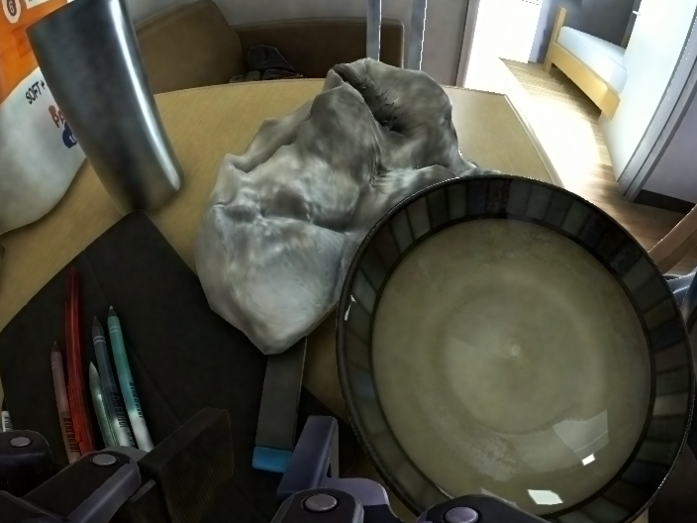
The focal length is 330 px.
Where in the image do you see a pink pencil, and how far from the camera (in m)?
(56,363), 0.150 m

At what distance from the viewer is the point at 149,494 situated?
4.0cm

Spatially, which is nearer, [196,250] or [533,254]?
[196,250]

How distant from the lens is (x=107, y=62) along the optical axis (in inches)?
5.85

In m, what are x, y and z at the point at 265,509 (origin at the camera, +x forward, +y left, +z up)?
(0.121, 0.039, -0.116)

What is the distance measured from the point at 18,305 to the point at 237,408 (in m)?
0.26

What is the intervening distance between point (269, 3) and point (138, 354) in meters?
1.18

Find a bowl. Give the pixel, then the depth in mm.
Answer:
(522, 382), 160 mm

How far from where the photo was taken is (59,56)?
122 millimetres

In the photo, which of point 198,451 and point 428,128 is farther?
point 428,128

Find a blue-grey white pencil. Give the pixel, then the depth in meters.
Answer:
(102, 350), 0.159 meters

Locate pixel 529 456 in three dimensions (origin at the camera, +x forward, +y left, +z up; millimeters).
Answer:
(130, -92, -100)

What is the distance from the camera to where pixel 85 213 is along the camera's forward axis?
259 millimetres

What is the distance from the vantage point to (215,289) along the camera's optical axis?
0.16 meters

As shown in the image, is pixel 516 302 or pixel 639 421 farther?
pixel 516 302

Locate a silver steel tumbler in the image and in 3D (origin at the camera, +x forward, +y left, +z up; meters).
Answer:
(129, 121), at (0.189, 0.161, 0.101)

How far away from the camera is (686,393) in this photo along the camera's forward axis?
0.10m

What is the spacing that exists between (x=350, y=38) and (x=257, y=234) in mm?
1026

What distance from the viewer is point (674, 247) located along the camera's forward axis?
11.03 inches

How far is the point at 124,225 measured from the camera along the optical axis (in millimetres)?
228

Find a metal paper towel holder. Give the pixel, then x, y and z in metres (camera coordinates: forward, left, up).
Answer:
(418,21), at (0.181, -0.047, 0.164)
